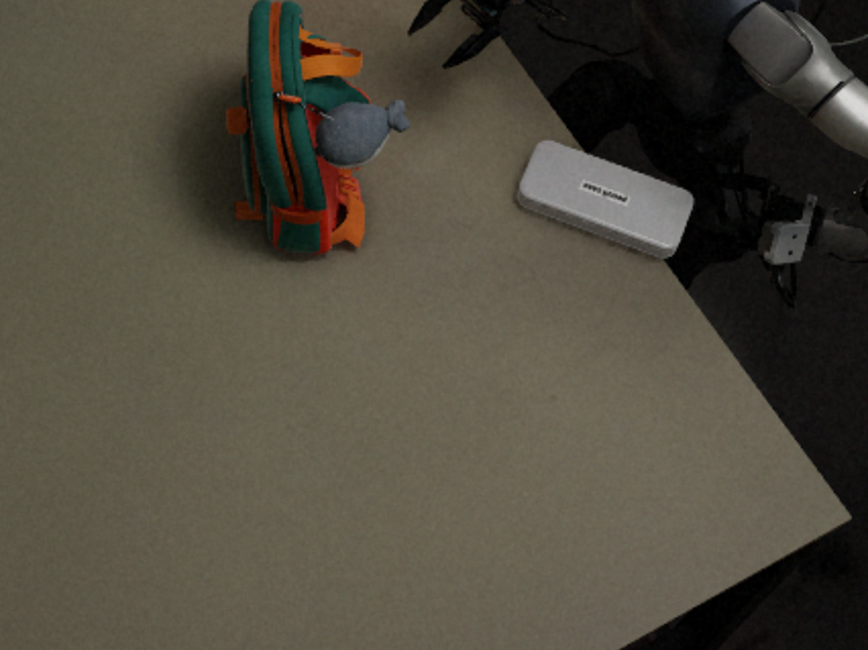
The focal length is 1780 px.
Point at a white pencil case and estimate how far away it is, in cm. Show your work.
Position in the image: (598, 202)
Edges: (526, 169), (684, 228)
Size in pixels = √((684 − 526)² + (228 − 169)²) = 169 px
Real size ≈ 20.0 cm
Depth = focal length × real size ÷ size in pixels = 1780 × 20.0 ÷ 169 = 210.7 cm
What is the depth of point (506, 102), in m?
2.242
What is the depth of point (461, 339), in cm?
208.5
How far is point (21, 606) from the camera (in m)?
1.935
